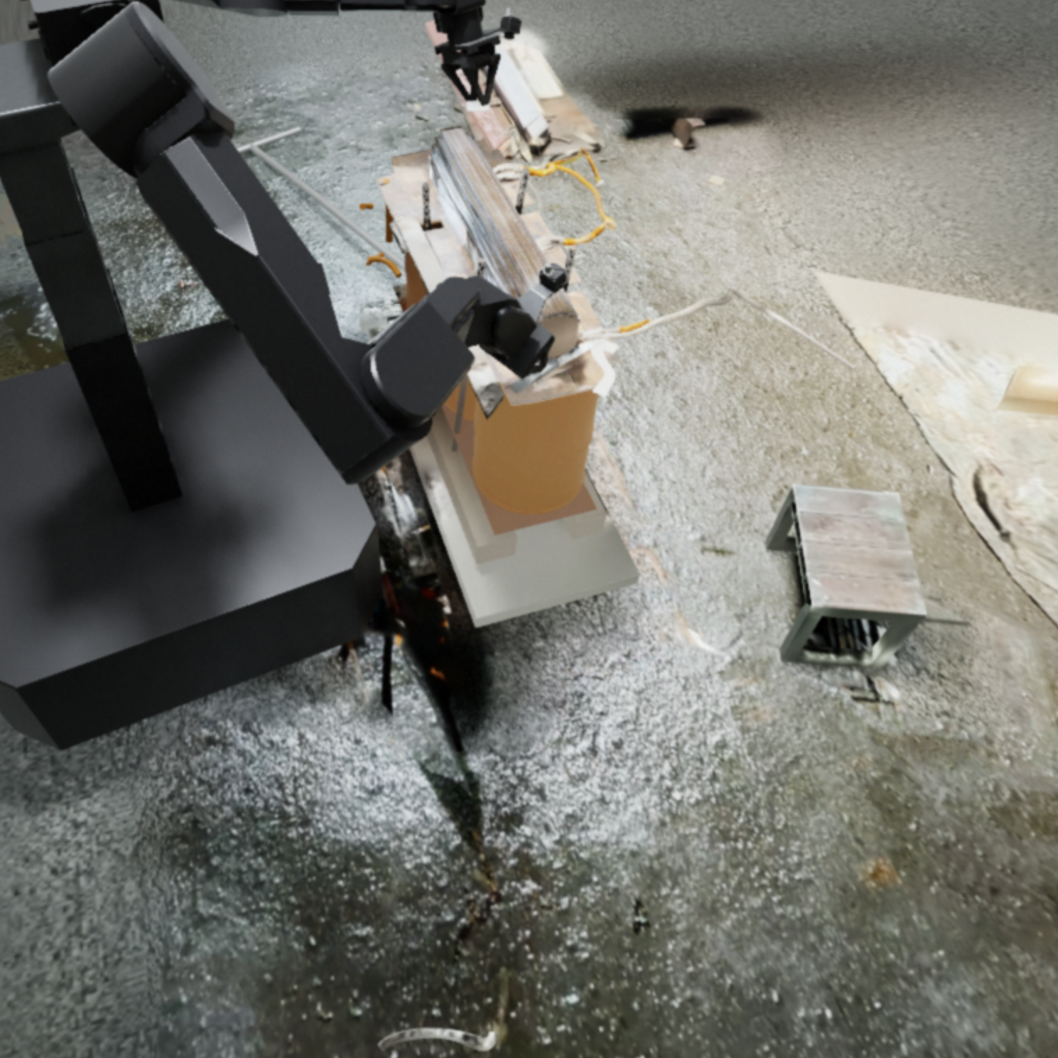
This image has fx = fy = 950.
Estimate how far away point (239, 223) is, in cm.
83.0
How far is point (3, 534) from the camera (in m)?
1.439
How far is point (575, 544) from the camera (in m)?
1.621
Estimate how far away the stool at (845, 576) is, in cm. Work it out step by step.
Actual size ≈ 29.4 cm
Endpoints: (835, 488), (857, 667)
Apparent size = √((857 − 835)² + (667 − 488)²) = 180 px
Depth = focal length × actual size ÷ apparent size = 950 × 29.4 ÷ 180 = 155.2 cm
